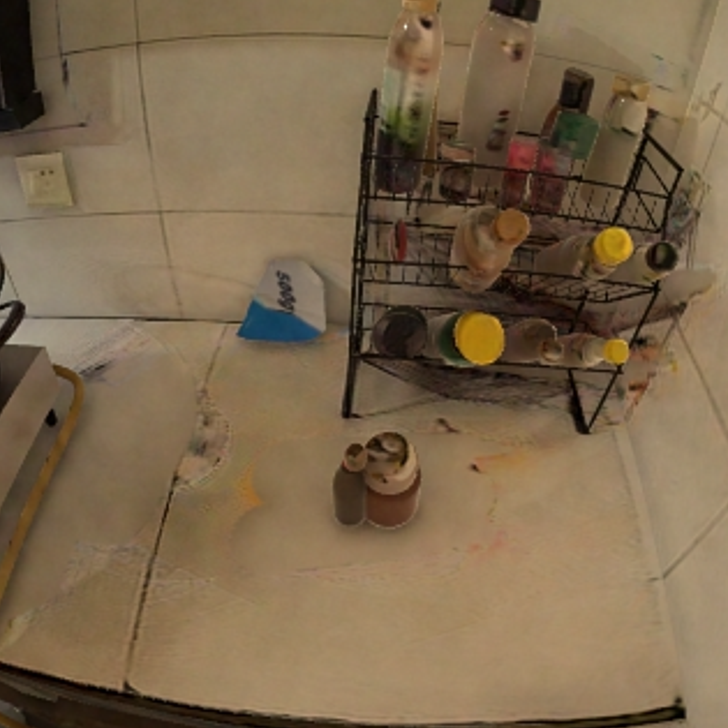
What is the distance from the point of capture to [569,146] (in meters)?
0.515

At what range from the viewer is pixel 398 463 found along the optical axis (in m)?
0.578

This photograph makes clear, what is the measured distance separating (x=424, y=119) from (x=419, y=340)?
0.264 metres

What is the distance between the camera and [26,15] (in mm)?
531

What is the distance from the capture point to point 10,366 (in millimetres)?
654

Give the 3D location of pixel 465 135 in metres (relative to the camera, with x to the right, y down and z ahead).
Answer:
(0.109, -0.261, 0.584)

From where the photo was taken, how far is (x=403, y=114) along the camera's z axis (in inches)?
20.50

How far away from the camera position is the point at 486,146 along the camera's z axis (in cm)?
57.9

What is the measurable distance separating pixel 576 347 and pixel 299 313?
0.405m

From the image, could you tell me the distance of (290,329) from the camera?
2.727 feet

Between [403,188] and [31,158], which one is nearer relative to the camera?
[403,188]

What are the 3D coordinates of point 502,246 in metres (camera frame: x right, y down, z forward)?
(0.126, -0.110, 0.490)

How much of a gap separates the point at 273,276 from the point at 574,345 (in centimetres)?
43.2

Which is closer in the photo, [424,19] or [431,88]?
[424,19]

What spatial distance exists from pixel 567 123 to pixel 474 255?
17.2 centimetres

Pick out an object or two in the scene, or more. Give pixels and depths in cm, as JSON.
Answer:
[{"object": "green spice jar", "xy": [578, 128], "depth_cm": 49.7}, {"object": "yellow capped bottle", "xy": [592, 250], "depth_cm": 50.4}]

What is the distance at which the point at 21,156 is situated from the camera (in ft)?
2.234

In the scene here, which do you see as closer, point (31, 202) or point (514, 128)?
point (514, 128)
